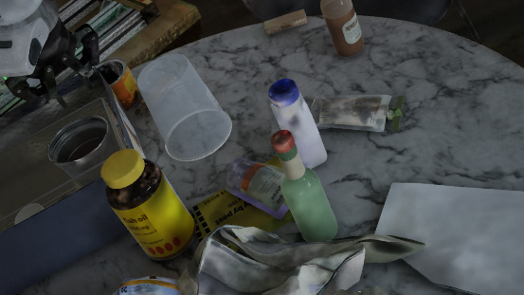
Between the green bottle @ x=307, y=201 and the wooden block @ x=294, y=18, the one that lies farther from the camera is the wooden block.
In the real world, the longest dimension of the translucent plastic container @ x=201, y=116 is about 16.9 centimetres.
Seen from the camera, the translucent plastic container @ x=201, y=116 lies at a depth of 109.3 centimetres.
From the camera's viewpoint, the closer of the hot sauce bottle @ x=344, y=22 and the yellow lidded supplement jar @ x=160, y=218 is the yellow lidded supplement jar.
